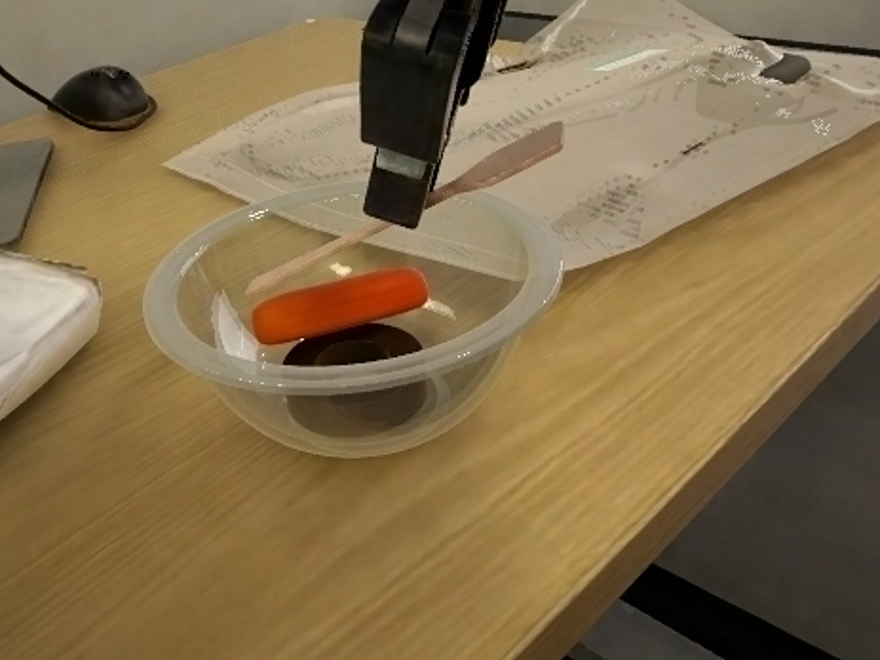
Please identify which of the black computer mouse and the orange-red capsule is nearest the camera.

The orange-red capsule.

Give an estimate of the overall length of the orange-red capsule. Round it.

9 cm.

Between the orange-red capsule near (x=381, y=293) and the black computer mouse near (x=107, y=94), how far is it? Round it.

50 cm.

